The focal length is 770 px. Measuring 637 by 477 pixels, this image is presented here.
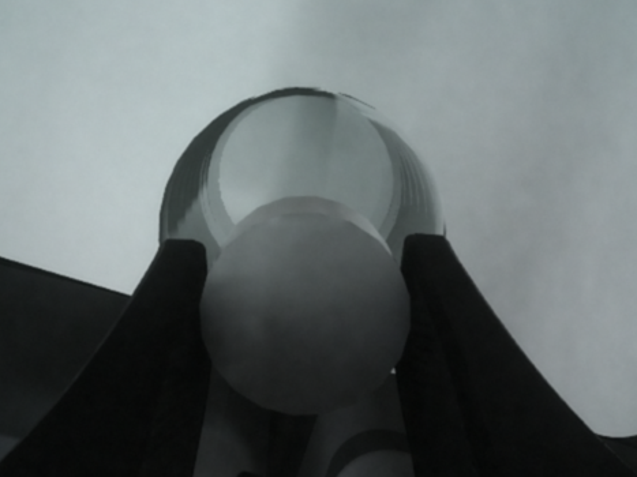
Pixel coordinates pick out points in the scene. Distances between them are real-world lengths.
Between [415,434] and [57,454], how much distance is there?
54 mm

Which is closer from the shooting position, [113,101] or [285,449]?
[113,101]

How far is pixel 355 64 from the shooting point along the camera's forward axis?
358 millimetres

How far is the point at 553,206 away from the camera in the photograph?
373mm

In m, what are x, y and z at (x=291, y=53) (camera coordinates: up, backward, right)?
(0.086, -0.356, -0.013)

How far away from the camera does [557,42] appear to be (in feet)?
1.18

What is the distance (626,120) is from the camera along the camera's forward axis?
0.37 m

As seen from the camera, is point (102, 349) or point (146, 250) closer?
point (102, 349)

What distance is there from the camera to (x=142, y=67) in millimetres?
355

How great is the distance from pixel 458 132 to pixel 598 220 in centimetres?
8.1

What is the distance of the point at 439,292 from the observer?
0.10 metres

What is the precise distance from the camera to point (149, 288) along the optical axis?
103 mm

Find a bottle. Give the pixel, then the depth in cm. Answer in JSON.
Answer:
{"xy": [287, 297], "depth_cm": 10.8}

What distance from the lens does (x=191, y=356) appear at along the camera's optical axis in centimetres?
10.6

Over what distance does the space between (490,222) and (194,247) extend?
0.28 metres

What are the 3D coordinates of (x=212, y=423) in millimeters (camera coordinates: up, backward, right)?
(-179, -744, -103)

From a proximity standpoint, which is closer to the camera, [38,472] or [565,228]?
[38,472]

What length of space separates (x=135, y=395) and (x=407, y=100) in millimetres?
295
